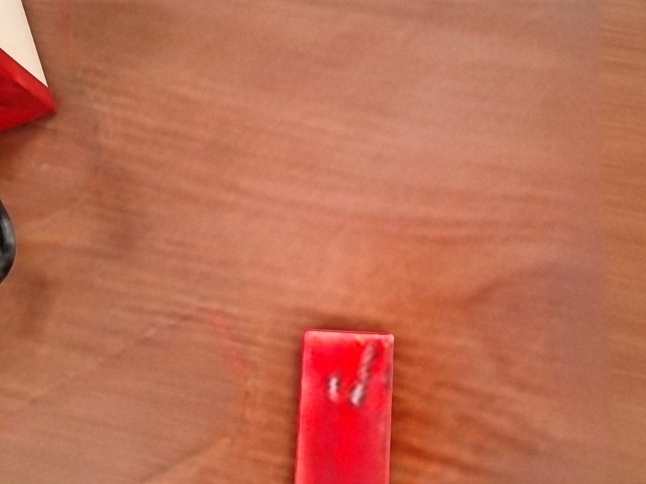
Say the depth of the spot at x=293, y=149. Use metres. Roughly is fine. Answer in a sentence. From the viewpoint of this photo, the spot at x=293, y=149 is 0.19m away.
How far off is the red block near x=347, y=386 from the spot at x=505, y=408 (metres)? Roughly is fine. Answer in a sentence. The 3D distance between the spot at x=505, y=408 and the red block near x=347, y=386 comes to 0.05m.
Who's closer to the camera, the red block near x=347, y=386 or the spot at x=76, y=57? Answer in a sentence. In the comparison between the red block near x=347, y=386 and the spot at x=76, y=57, the closer to the camera is the red block near x=347, y=386.
Guess how far the spot at x=159, y=230 is from the lens. Use metres. Roughly is fine. Answer in a sentence. Relative to the camera, the spot at x=159, y=230 sits at a depth of 0.19m.
